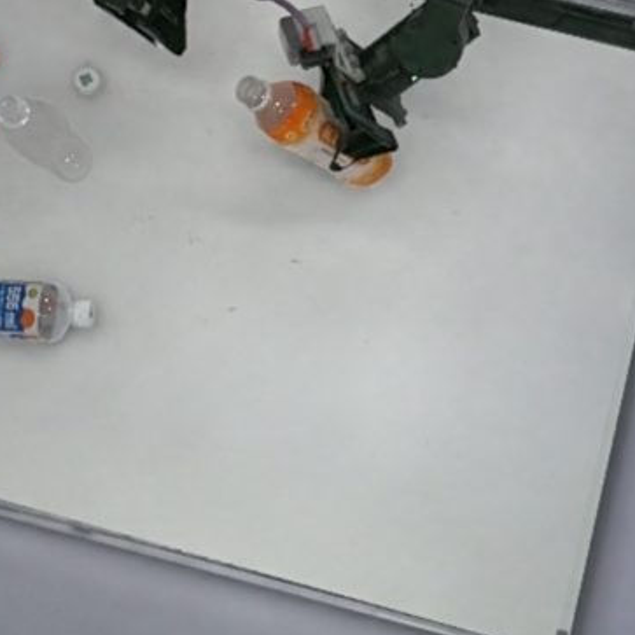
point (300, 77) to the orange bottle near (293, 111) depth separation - 21.2 cm
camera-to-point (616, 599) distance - 97.1 cm
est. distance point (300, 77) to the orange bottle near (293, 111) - 23.0 cm
